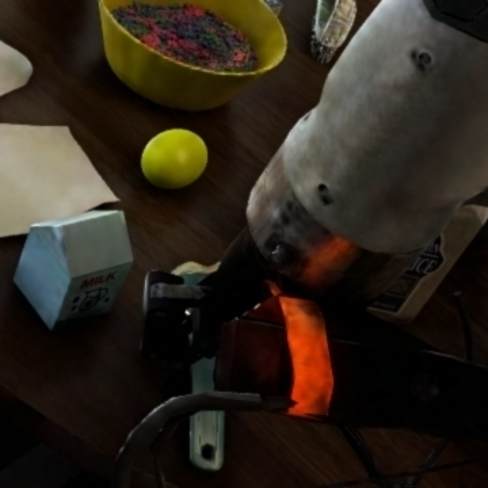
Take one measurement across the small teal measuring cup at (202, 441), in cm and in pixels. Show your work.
True size: about 2.2 cm
Endpoints: (189, 441), (223, 441)
Apparent size = 223 - 189 = 34 px
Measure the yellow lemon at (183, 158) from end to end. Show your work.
True size: about 5.2 cm
Endpoints: (142, 158), (207, 158)
Apparent size = 207 - 142 = 65 px
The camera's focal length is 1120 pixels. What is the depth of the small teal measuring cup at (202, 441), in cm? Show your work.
Depth = focal length * true size / apparent size = 1120 * 2.2 / 34 = 72.5 cm
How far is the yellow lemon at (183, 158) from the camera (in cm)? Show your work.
Depth = focal length * true size / apparent size = 1120 * 5.2 / 65 = 89.6 cm
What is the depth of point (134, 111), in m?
0.959
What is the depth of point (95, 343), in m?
0.752
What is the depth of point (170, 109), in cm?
97.7
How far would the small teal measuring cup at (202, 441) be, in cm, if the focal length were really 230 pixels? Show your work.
Depth = focal length * true size / apparent size = 230 * 2.2 / 34 = 14.9 cm
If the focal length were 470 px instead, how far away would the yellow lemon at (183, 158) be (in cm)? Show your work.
Depth = focal length * true size / apparent size = 470 * 5.2 / 65 = 37.6 cm
